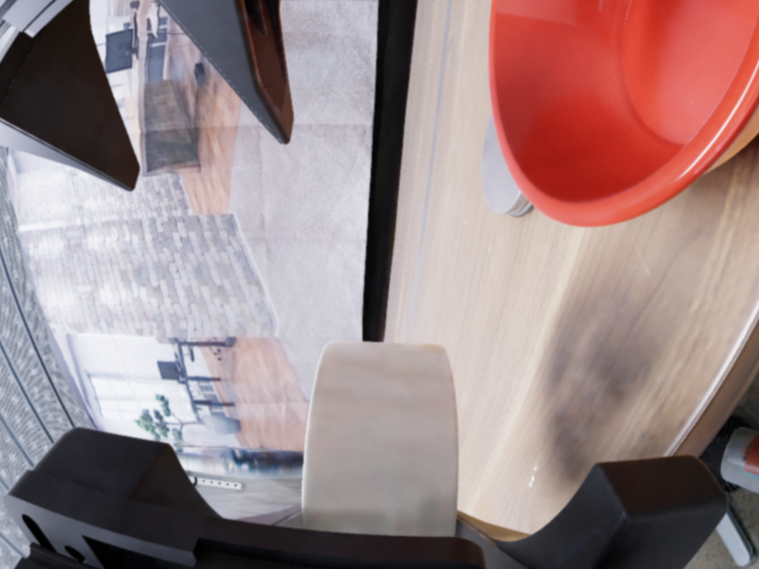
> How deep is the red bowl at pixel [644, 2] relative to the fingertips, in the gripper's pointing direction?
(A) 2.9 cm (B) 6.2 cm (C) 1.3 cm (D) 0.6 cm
B
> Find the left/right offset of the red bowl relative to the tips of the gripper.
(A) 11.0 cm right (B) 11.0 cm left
A
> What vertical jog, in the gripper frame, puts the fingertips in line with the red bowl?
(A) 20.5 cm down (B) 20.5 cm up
B
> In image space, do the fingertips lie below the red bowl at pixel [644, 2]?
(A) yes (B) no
A
